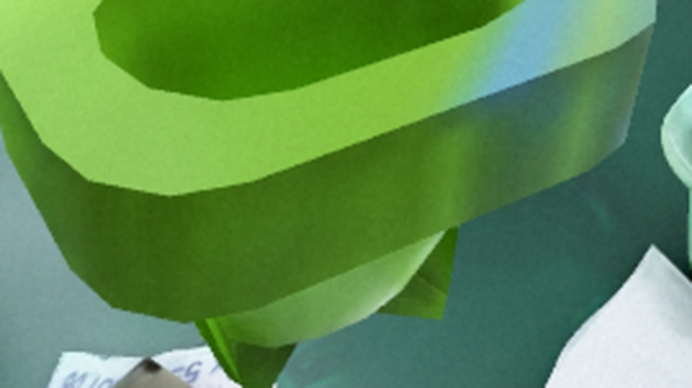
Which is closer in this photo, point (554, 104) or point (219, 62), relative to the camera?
point (554, 104)

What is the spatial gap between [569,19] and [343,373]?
0.356 m

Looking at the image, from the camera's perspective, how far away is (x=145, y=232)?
0.138 metres

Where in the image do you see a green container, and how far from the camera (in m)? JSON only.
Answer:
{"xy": [320, 70], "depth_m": 0.202}

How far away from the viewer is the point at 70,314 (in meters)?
0.523

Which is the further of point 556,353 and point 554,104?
point 556,353

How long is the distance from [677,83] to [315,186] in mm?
574

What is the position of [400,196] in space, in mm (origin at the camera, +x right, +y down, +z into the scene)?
(8, 0, 153)

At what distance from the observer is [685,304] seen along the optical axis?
527 mm

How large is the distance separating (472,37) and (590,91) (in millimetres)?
20

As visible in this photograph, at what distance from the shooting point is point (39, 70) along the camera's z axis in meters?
0.151

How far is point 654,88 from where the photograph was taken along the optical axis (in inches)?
26.28

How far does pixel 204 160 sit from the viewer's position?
13.8 cm

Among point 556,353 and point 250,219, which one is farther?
point 556,353

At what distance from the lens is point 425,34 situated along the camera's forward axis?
0.656ft

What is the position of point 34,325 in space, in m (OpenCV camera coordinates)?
(-0.150, 0.063, 0.518)

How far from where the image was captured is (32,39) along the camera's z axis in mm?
157

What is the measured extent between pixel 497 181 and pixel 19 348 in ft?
1.294
